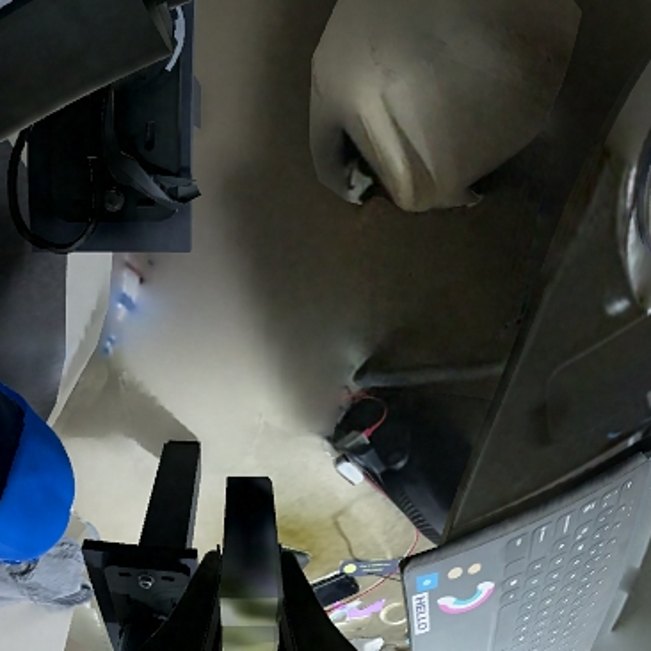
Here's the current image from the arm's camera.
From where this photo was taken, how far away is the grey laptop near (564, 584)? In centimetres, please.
31.2 centimetres.

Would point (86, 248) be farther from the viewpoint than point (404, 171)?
No.

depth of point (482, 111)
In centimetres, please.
48.8 centimetres.

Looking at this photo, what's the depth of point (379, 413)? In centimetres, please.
63.1 centimetres.

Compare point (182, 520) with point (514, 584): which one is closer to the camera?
Point (514, 584).

